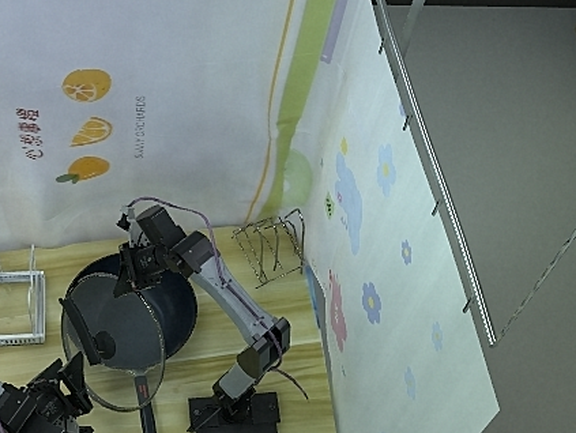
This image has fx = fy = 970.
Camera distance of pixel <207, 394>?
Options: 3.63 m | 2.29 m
2.29 m
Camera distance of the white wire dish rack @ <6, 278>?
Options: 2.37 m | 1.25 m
2.37 m
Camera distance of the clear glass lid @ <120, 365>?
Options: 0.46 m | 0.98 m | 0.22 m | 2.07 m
2.07 m
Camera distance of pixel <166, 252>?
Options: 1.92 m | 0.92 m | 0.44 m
1.92 m
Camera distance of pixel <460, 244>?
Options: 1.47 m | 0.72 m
1.47 m
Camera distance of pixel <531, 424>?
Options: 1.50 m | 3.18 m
3.18 m
